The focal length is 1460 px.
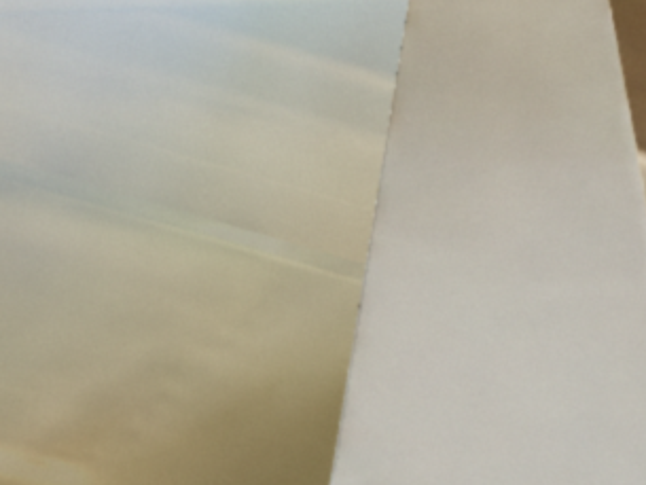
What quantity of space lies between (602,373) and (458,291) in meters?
0.038

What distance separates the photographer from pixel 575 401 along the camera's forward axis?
247 millimetres

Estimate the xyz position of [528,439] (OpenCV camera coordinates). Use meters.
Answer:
(0.033, 0.032, 0.239)

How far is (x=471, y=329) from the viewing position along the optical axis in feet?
0.883

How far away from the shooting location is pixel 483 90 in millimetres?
366

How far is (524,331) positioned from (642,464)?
43 mm

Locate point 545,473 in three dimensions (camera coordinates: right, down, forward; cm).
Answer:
(3.5, 3.6, 23.1)

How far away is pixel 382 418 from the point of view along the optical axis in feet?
0.810

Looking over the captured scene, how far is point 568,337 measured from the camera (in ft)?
0.867

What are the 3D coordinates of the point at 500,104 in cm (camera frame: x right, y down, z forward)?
(4.4, -3.4, 35.7)

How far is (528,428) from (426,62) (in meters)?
0.164

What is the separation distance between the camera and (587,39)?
1.281ft

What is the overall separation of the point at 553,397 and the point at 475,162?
93mm

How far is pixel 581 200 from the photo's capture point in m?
0.310

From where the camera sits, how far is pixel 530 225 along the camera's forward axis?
0.302 meters

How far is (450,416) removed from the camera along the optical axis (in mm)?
246
